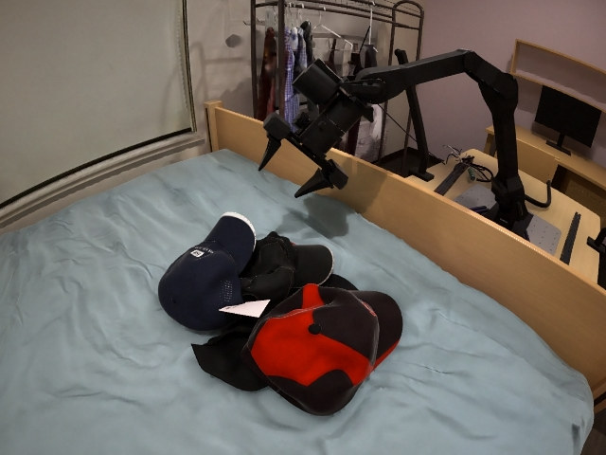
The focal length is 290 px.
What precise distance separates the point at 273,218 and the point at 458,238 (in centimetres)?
44.9

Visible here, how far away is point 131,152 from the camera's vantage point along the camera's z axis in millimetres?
1312

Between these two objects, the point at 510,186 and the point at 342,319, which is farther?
the point at 510,186

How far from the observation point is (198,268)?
0.46m

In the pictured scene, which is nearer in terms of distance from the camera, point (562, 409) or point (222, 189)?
point (562, 409)

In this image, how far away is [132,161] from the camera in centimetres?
126.2

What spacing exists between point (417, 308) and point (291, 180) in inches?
21.08

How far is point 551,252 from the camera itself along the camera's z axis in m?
0.58

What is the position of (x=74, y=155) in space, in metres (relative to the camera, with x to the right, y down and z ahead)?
(-1.126, -0.352, 1.097)

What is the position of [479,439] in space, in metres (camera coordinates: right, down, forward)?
(0.264, 0.317, 0.298)

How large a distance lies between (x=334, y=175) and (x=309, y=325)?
0.914 feet

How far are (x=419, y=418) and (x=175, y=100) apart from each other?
1636mm

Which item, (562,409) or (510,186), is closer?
(562,409)

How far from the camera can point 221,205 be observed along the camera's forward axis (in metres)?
0.80

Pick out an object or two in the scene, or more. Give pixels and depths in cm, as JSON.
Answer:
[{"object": "navy cap", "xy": [204, 277], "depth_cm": 44.7}, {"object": "hanging clothes", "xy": [292, 52], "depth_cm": 124.6}]

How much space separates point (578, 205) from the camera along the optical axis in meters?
0.82

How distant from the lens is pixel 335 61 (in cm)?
196.9

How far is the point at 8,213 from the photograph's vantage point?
86.3 cm
